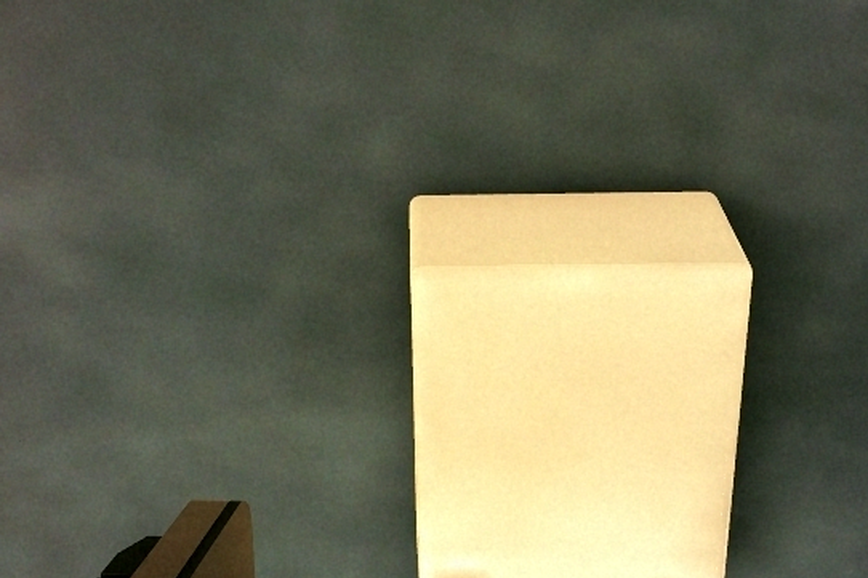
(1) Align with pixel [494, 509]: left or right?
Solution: Left.
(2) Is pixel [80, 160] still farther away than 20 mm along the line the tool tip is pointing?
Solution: Yes.
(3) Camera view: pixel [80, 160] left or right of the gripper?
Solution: Left.
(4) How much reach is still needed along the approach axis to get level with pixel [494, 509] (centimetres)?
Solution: 3.0 cm.
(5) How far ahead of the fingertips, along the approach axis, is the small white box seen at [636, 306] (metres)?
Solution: 0.022 m.
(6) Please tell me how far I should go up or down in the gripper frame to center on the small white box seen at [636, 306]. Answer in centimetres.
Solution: Up by 3.0 cm.
